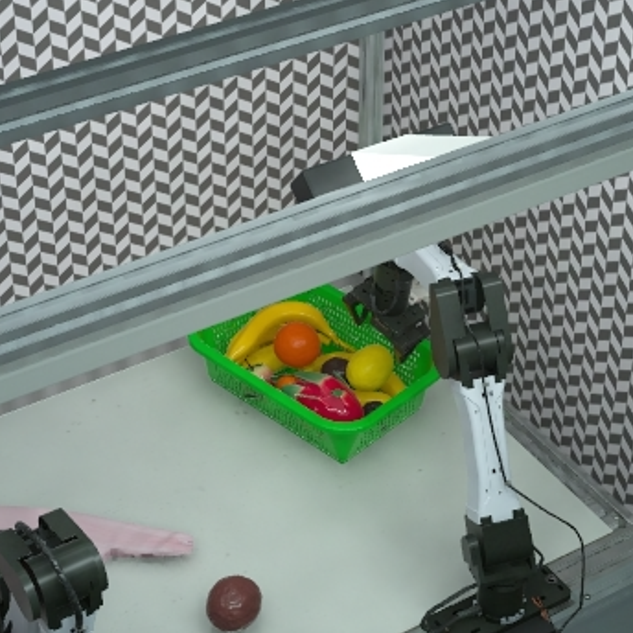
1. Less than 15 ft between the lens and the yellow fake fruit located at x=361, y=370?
yep
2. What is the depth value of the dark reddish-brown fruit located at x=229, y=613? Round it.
7 ft
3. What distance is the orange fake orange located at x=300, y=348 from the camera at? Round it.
9 ft
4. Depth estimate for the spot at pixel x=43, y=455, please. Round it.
8 ft
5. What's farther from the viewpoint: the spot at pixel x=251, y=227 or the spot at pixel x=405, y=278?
the spot at pixel x=405, y=278
